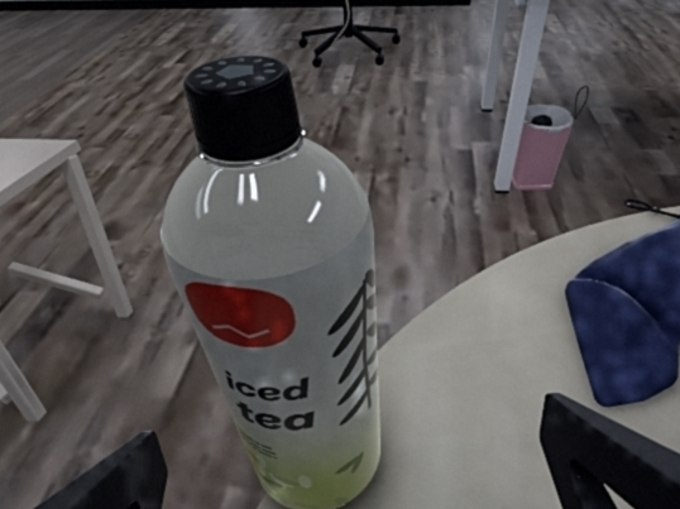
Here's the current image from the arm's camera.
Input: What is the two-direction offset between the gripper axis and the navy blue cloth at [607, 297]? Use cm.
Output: Right by 19.1 cm / down by 8.1 cm.
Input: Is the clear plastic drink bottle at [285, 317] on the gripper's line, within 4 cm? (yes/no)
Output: Yes.
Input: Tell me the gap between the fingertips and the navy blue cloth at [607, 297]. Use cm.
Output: 29.3 cm.
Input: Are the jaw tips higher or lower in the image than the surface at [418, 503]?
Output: Higher.
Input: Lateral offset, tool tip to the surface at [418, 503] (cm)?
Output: Right by 4.0 cm.
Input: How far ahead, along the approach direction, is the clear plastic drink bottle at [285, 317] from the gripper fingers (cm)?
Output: 4.6 cm.
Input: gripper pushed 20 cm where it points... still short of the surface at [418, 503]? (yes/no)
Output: No.
